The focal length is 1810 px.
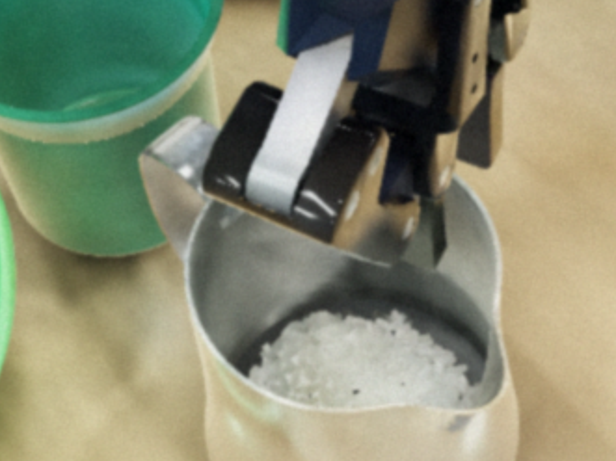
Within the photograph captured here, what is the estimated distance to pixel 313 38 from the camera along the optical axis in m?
0.318

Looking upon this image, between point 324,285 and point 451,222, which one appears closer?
point 451,222

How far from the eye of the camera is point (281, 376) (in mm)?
465

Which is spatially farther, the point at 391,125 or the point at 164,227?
the point at 164,227

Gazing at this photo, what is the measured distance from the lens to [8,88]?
19.59 inches

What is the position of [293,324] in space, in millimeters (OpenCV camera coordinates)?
(-4, 24, 474)

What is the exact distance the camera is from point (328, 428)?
0.384 metres

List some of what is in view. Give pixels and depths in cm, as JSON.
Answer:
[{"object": "dark green cup", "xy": [54, 45], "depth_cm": 50.4}]

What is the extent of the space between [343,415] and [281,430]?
0.73 inches

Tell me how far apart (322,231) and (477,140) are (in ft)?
0.371

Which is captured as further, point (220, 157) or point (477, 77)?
point (477, 77)

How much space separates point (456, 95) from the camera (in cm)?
34.8

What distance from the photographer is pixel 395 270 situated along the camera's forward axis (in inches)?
18.26

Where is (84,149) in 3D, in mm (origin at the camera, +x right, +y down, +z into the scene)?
(-55, -20, 446)

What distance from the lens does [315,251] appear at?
45.5 cm

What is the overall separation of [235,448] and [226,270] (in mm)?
43

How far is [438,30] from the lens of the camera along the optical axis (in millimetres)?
343

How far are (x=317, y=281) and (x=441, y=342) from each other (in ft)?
0.119
